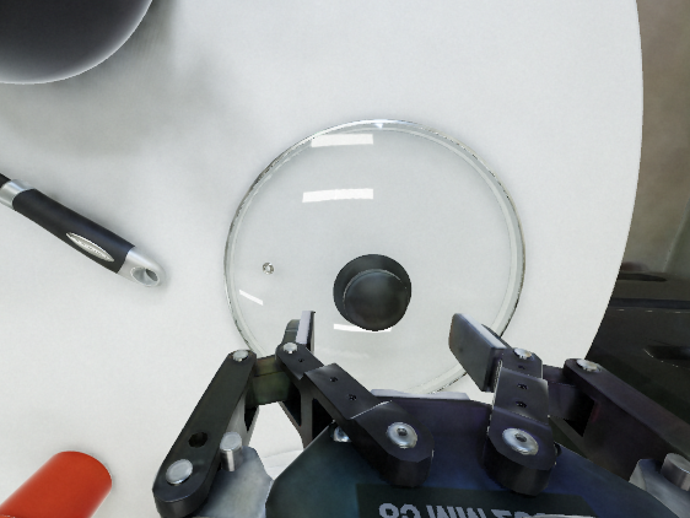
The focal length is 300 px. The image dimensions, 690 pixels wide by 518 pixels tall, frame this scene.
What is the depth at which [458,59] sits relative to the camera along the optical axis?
0.766 ft

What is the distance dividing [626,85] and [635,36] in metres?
0.029

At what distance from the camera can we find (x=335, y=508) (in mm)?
56

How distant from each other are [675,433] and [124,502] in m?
0.489

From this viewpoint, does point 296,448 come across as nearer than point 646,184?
Yes

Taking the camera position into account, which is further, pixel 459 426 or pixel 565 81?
pixel 565 81

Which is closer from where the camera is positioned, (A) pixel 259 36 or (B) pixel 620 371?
(A) pixel 259 36

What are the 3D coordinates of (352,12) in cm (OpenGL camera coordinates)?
(0.1, 16.5, -22.2)

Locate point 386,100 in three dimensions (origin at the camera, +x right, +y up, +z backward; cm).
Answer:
(2.5, 11.3, -23.5)

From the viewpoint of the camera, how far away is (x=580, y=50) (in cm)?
23.9

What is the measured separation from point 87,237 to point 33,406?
0.765 feet

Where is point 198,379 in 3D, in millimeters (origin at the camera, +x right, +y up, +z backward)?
(-153, -126, -275)

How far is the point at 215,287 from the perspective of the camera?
0.256m

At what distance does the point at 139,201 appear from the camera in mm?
236

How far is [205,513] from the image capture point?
5.7cm

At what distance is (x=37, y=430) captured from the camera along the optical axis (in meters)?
0.277

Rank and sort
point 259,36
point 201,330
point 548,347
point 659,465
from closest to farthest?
point 659,465
point 259,36
point 201,330
point 548,347

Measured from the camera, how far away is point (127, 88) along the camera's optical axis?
218 millimetres

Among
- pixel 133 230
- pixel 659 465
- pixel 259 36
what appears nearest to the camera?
pixel 659 465

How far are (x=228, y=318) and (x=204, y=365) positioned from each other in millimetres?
59

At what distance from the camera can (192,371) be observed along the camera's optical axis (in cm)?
27.2

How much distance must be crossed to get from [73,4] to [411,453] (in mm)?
251

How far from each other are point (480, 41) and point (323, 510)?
280 mm
